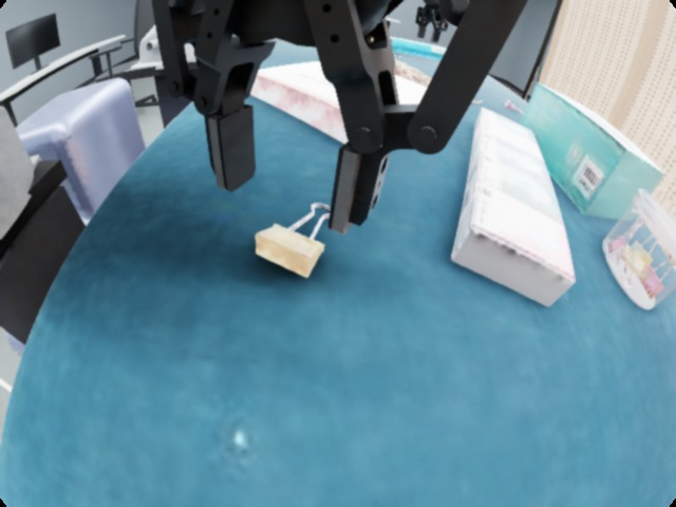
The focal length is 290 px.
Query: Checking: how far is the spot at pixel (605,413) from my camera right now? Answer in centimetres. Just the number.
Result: 10.2
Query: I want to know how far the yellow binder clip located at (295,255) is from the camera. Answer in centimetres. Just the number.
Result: 14.0
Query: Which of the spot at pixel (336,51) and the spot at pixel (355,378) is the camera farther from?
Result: spot at pixel (355,378)
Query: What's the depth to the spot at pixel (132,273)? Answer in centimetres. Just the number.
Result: 13.4
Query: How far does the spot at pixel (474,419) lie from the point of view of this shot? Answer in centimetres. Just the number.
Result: 10.6
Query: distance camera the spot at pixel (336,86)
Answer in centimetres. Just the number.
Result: 7.3
